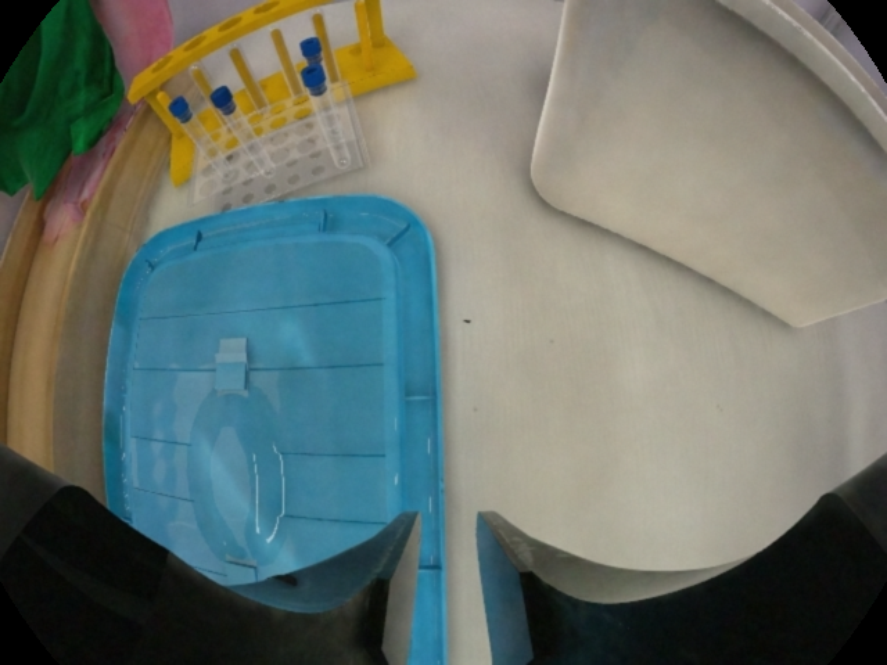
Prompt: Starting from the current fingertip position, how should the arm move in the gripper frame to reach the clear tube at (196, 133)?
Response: left: 6.7 inches, up: 5.9 inches and forward: 5.5 inches

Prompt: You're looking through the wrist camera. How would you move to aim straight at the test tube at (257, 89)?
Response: left: 5.8 inches and up: 7.4 inches

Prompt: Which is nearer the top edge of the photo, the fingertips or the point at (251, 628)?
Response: the fingertips

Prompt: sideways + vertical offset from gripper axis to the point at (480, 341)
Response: right: 0.8 inches and up: 0.4 inches

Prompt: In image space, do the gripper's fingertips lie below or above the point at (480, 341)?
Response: below

